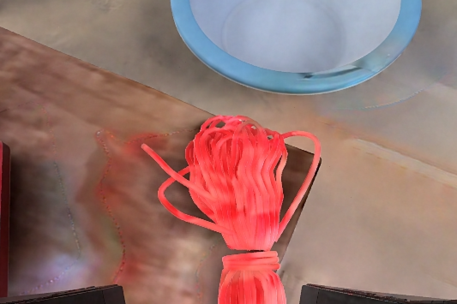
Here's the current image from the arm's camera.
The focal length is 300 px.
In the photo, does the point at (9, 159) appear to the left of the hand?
Yes
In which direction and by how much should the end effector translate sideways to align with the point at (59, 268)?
9.5 centimeters left, roughly.
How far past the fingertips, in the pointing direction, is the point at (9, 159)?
Approximately 10.1 centimeters.
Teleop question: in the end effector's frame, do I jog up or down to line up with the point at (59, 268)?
The gripper should go down.
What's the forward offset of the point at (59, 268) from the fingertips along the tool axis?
I'd say 5.9 centimeters.
